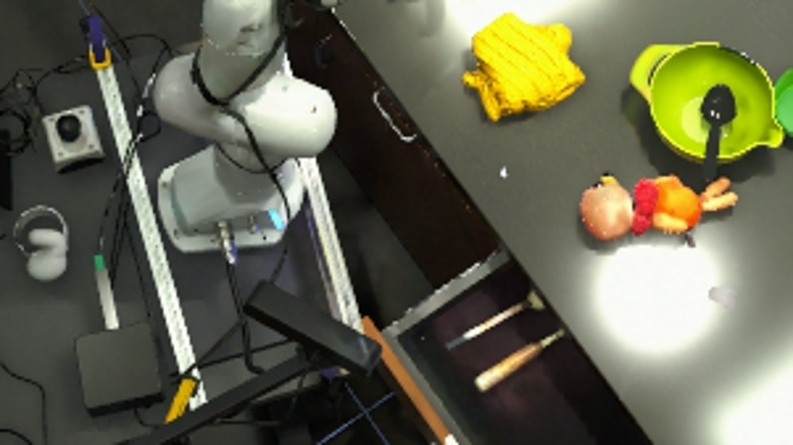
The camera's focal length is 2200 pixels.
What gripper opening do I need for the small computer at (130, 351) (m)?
0.12 m
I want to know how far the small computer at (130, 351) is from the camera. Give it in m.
3.24 m
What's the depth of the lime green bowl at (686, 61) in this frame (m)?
3.36 m
